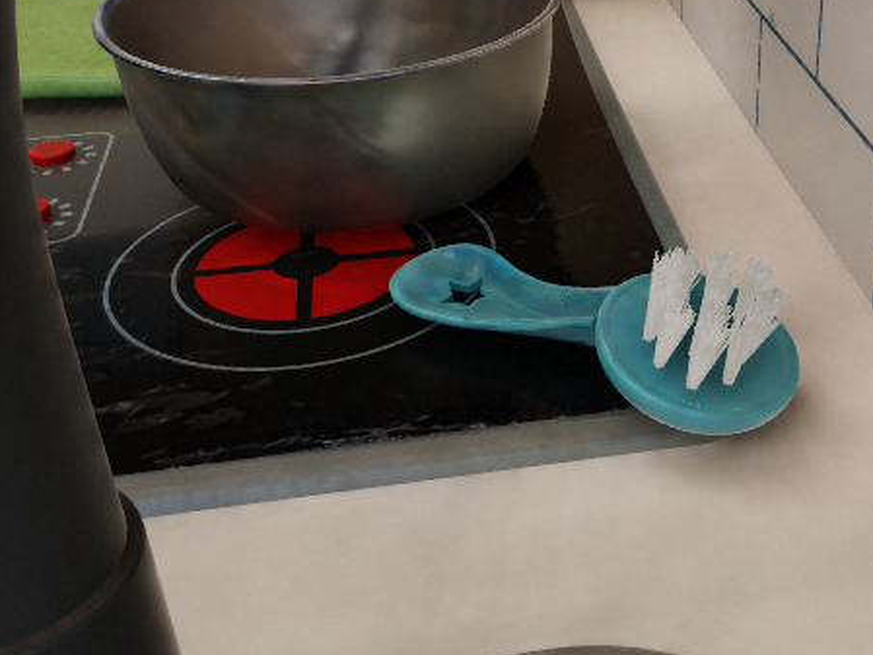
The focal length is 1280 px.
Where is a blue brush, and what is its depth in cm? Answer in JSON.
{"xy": [693, 356], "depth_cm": 23.4}
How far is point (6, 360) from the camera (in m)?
0.083
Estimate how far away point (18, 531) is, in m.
0.087
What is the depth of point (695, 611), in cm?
21.4
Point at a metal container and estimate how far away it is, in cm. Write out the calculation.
Pixel: (269, 100)
Edge pixels: (121, 81), (548, 81)
Apparent span = 548 − 121 = 427 px
True span ≈ 10.1 cm
Distance from the camera = focal length × true span ÷ apparent span = 1280 × 10.1 ÷ 427 = 30.3 cm
